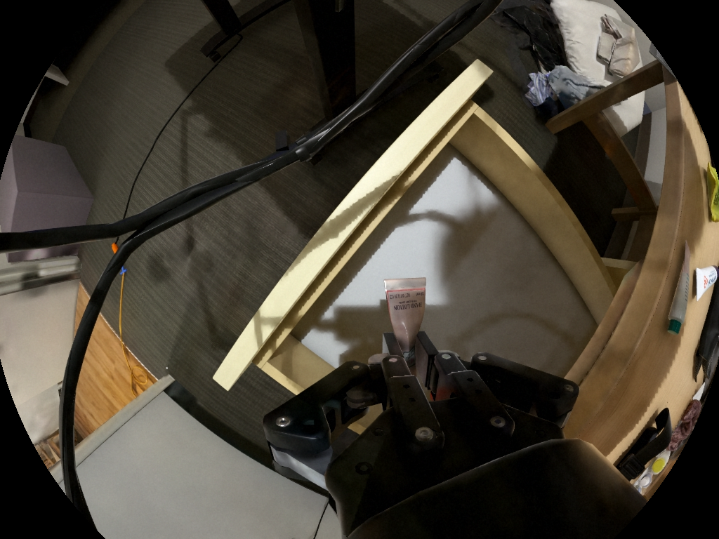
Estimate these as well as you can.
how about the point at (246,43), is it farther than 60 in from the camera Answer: nope
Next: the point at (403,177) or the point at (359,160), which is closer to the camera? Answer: the point at (403,177)
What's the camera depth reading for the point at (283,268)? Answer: ~33.2 in
